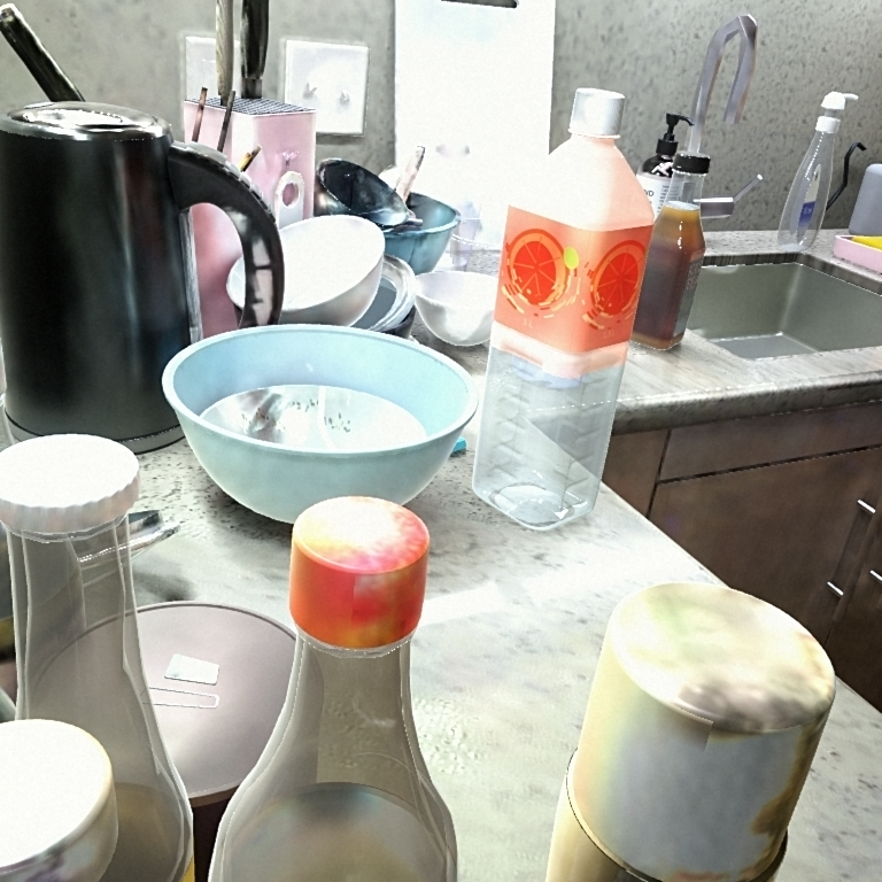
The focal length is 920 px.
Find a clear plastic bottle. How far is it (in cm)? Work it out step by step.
Position in the image: (536, 371)
Endpoints: (519, 523), (597, 134)
Span in pixels = √((597 - 519)² + (523 - 134)²) = 397 px
Real span ≈ 27.5 cm
Distance = focal length × real span / span in pixels = 920 × 27.5 / 397 = 63.7 cm
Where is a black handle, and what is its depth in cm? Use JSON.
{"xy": [54, 74], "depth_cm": 78.5}
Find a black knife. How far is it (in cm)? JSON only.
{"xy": [256, 37], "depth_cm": 89.2}
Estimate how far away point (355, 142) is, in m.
1.31
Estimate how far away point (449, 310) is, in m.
0.96
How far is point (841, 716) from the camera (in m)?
0.54
